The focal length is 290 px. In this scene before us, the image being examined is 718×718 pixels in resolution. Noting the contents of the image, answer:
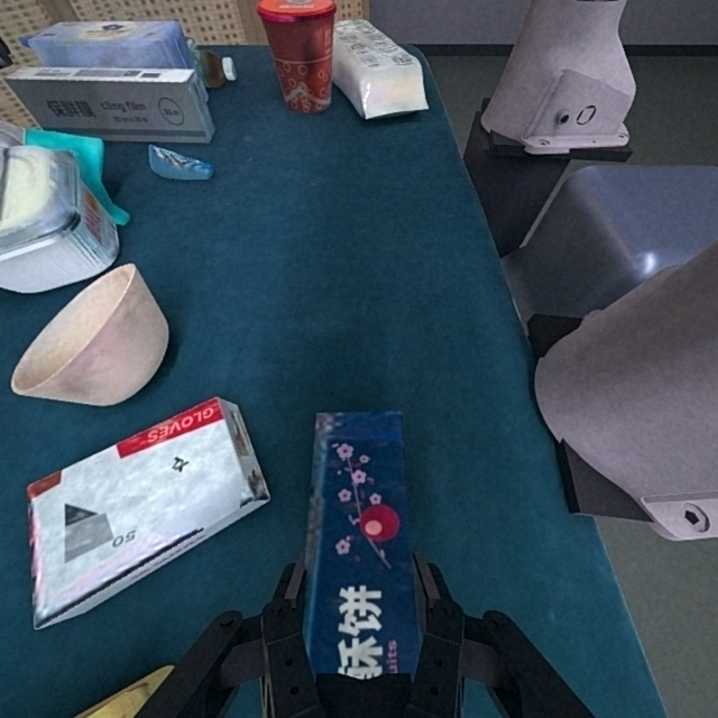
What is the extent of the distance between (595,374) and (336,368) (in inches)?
7.56

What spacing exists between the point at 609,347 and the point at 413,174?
0.36m

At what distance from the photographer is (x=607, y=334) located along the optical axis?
0.19 meters

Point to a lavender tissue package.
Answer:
(140, 42)

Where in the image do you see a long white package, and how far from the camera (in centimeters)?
(374, 92), 46.0 centimeters

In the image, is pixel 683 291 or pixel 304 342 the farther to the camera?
pixel 304 342

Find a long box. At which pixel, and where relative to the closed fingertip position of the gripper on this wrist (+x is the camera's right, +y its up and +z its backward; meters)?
[166, 109], offset (-0.288, 0.491, -0.267)

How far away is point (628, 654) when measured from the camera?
0.548 feet

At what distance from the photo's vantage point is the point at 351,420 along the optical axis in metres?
0.18

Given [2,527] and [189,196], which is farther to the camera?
[189,196]

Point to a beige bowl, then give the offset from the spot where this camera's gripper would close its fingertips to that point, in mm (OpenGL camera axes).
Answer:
(73,367), offset (-177, 114, -17)

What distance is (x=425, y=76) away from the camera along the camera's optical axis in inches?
23.71

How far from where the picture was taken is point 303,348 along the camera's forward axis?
0.27m

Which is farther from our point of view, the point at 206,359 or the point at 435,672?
the point at 206,359

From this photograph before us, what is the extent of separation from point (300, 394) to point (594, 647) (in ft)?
0.81

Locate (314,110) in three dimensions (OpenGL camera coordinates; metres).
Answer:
(-0.080, 0.447, -0.514)

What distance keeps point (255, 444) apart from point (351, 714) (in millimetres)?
168

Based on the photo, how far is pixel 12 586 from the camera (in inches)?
7.19

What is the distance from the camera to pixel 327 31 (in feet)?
1.44

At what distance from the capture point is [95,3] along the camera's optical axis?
730 millimetres

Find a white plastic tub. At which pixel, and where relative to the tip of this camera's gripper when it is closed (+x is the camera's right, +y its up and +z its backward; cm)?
[37, 260], offset (-30.6, 21.2, -11.2)

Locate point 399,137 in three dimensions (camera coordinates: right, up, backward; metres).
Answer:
(0.068, 0.367, -0.473)
